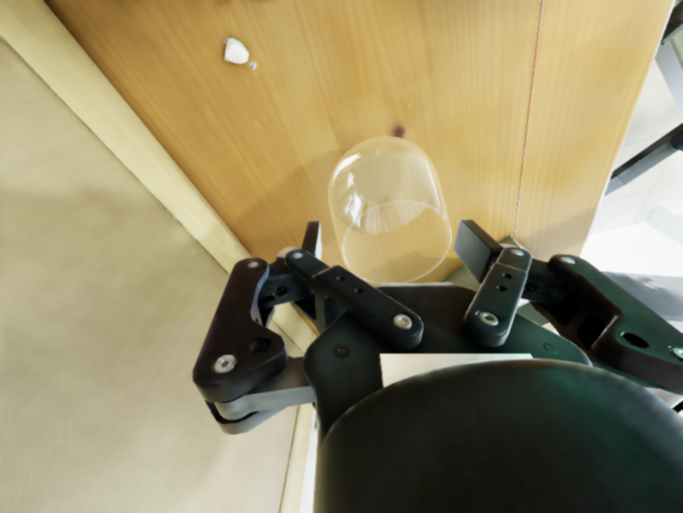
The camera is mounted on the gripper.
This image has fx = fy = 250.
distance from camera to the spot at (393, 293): 94 millimeters
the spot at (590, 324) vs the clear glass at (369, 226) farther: the clear glass at (369, 226)
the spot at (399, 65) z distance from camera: 185 millimeters
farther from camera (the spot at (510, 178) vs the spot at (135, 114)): the spot at (510, 178)
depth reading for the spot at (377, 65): 185 millimeters
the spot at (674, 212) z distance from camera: 1200 millimeters
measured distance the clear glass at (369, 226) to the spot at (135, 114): 219 millimeters
